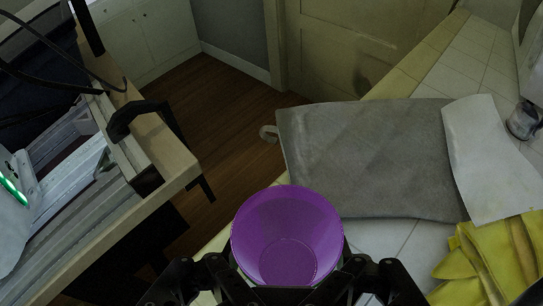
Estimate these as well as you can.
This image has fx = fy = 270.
<question>How much further along its pointing direction must the tool tip go to reach the level of the small metallic container at 529,123? Answer in a sentence.</question>
<answer>The fingertips would come level with the small metallic container at 529,123 after a forward move of 12.6 centimetres.</answer>
<question>For alignment with the paper towel at 498,187, would you move the gripper left or right? Answer in a sentence.</question>
<answer>For alignment with the paper towel at 498,187, the direction of travel is right.</answer>
<question>In the gripper frame, what is the left/right and up/down move toward the small metallic container at 529,123? Answer in a sentence.</question>
<answer>Lining the jaws up with the small metallic container at 529,123 requires a translation of 38.7 centimetres right and 10.0 centimetres up.</answer>
<question>how far is the paper towel at 498,187 in front of gripper along the direction its pointing
Answer in a sentence.</question>
<answer>The gripper's remaining advance to be level with the paper towel at 498,187 is 3.6 centimetres.</answer>
<question>In the wrist view, how should the gripper be shifted to sit in line with the purple cup at 293,218? Answer in a sentence.</question>
<answer>The in-plane displacement between the gripper axis and the purple cup at 293,218 amounts to 0.4 centimetres right and 1.2 centimetres up.</answer>
<question>My hand camera: how far up or down to the paper towel at 498,187 from my aim? Answer in a sentence.</question>
<answer>In the wrist view, the vertical jog that puts the tool tip in line with the paper towel at 498,187 is 2.7 centimetres up.</answer>
